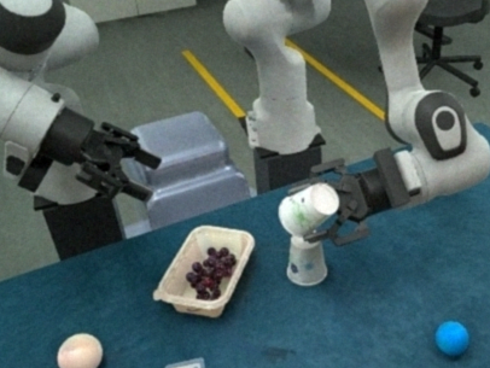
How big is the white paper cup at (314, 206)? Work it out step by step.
Physical size ≈ 10.0 cm
Edges: (282, 223), (337, 195)
Apparent size = √((337 − 282)² + (223 − 195)²) = 62 px
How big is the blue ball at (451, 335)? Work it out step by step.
Physical size ≈ 4.8 cm
Edges: (451, 322), (451, 354)
Apparent size = 354 − 322 = 32 px
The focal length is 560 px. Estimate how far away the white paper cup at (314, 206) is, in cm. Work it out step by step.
Depth = focal length × physical size / apparent size = 560 × 10.0 / 62 = 90.3 cm
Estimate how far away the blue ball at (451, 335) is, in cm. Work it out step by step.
Depth = focal length × physical size / apparent size = 560 × 4.8 / 32 = 84.0 cm
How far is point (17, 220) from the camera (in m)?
2.33
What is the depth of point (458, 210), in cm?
118.3
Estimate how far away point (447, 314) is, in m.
0.95
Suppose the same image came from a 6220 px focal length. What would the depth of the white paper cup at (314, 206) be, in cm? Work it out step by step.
Depth = focal length × physical size / apparent size = 6220 × 10.0 / 62 = 1003.2 cm
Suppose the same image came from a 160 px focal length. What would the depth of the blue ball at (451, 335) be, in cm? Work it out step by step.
Depth = focal length × physical size / apparent size = 160 × 4.8 / 32 = 24.0 cm
